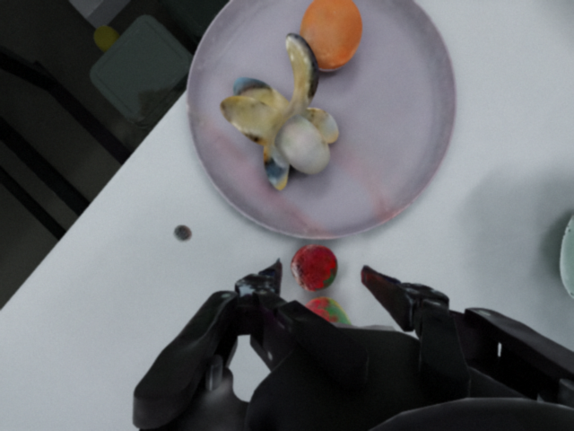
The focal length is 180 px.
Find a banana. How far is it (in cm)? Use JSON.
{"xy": [282, 127], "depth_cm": 15.5}
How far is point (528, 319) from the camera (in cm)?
19.8
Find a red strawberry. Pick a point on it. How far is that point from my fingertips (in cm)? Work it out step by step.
Where the fingertips would meet: pixel (320, 267), depth: about 19.1 cm
Red strawberry: pixel (308, 275), depth: about 16.6 cm
Forward = object depth - fingertip depth = 16.6 - 19.1 = -2.5 cm
Right of the fingertips: about -1.5 cm
Down from the fingertips: about 0.0 cm
Total distance = sqrt(forward^2 + right^2 + down^2) = sqrt((-2.5)^2 + (-1.5)^2 + 0.0^2) = 2.9 cm
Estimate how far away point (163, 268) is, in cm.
20.7
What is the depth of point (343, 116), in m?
0.19
